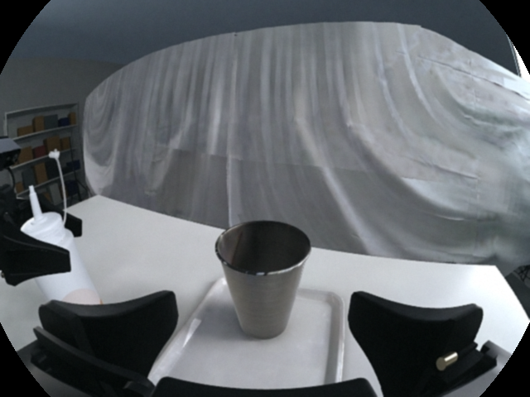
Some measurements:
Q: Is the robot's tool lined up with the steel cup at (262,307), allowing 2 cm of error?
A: Nope.
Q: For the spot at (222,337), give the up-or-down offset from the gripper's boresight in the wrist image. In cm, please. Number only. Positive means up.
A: -10.3
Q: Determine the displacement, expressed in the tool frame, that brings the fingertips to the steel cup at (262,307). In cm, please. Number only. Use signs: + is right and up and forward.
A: [-0.1, -3.5, 6.5]
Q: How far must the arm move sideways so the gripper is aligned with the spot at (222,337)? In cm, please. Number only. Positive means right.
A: -5.0
